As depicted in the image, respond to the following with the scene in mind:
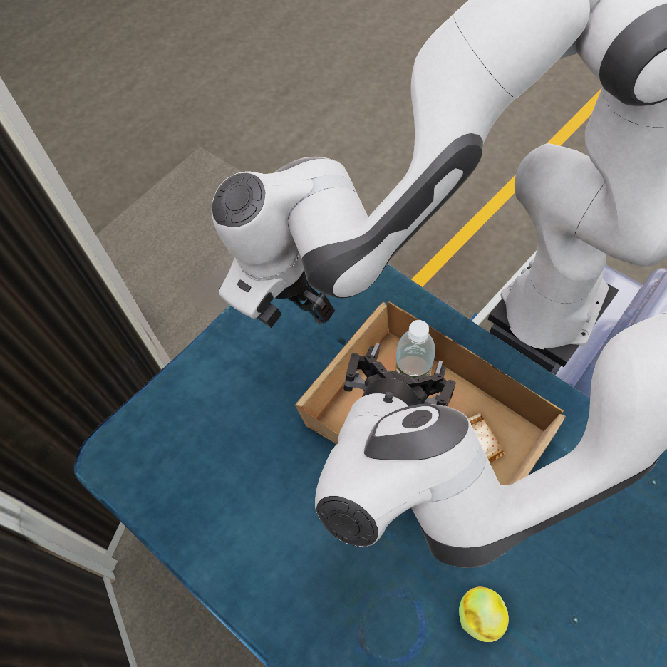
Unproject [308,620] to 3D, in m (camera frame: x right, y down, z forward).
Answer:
(-0.040, 0.455, 1.019)

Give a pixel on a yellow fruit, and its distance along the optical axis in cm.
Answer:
(481, 614), 94.3 cm

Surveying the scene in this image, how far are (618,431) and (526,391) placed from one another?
1.605ft

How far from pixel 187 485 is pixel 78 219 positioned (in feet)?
1.804

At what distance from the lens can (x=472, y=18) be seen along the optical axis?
2.091 feet

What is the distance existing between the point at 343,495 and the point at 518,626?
0.549m

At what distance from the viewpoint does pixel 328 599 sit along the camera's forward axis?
103.2 cm

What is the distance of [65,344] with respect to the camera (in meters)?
1.317

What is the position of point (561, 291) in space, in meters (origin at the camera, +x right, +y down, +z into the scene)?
(0.383, -0.070, 1.071)

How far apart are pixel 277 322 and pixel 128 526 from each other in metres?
0.463

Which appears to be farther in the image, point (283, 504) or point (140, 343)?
point (140, 343)

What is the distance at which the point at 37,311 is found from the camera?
1.204 meters

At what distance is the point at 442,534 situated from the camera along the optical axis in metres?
0.657

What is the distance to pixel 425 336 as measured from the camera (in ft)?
3.306

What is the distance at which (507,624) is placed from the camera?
957 millimetres

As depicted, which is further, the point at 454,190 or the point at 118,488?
the point at 118,488

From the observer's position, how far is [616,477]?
0.629 meters
